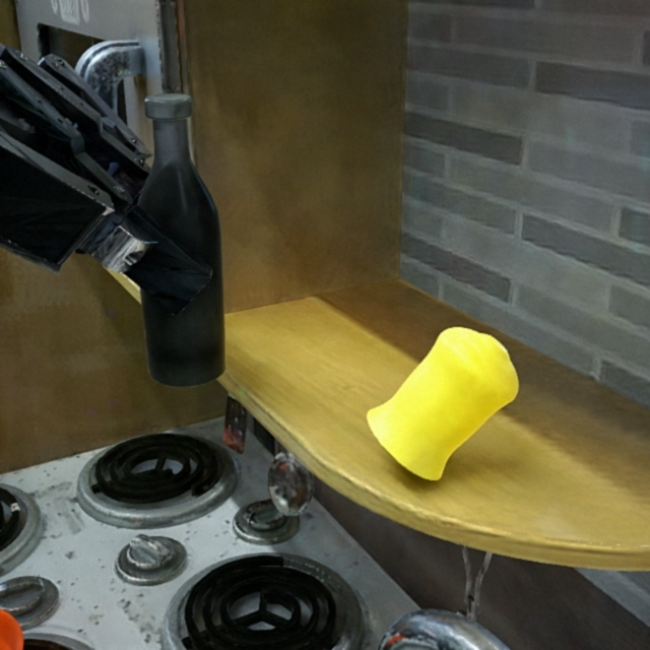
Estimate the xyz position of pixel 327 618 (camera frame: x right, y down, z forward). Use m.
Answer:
(0.002, 0.191, 0.562)

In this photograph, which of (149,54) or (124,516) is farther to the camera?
(124,516)

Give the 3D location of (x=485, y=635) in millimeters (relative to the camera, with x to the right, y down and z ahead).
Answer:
(56, 109, 302)

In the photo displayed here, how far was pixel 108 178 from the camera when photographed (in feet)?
0.98

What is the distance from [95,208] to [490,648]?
199 mm

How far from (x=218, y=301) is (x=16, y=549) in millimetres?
401

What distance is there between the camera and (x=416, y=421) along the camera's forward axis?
28.6cm

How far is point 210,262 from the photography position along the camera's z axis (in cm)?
32.2

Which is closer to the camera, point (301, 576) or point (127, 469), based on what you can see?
point (301, 576)

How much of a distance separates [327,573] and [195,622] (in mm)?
98

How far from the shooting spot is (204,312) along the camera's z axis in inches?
12.87

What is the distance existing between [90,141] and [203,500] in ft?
1.40

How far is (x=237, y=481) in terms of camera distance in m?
0.74

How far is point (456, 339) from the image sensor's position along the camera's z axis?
11.14 inches

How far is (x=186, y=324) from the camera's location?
12.81 inches

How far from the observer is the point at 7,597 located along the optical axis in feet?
1.93

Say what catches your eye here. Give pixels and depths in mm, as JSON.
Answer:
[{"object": "hob knob", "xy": [262, 512], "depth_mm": 673}, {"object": "hanging spatula", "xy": [230, 411], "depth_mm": 682}, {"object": "black bottle", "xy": [171, 200], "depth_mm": 309}]

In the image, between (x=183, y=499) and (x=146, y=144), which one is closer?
(x=146, y=144)
